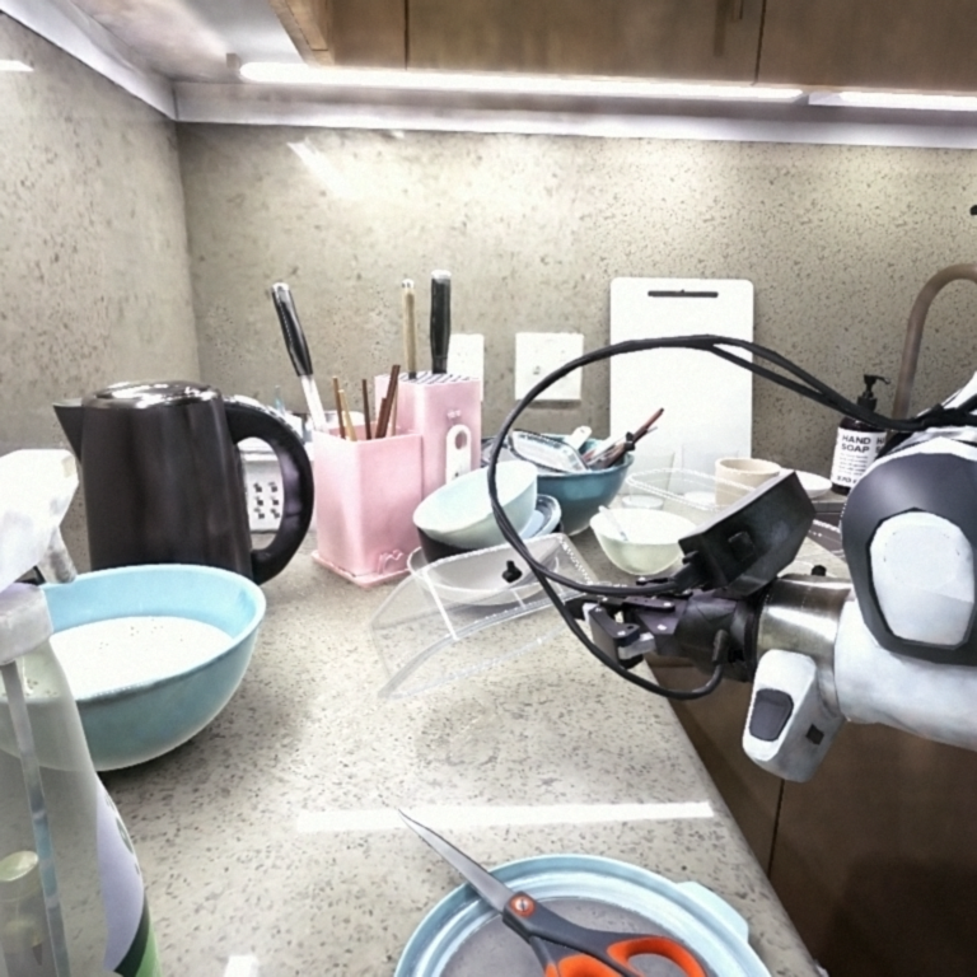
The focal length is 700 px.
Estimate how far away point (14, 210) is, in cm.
67.4
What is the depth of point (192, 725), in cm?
49.5
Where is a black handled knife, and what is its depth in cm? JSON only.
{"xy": [438, 304], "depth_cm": 89.7}
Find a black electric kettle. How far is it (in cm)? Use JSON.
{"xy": [134, 440], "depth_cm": 61.7}
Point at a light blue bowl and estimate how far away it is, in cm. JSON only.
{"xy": [191, 701], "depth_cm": 47.6}
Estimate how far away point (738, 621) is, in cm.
46.3
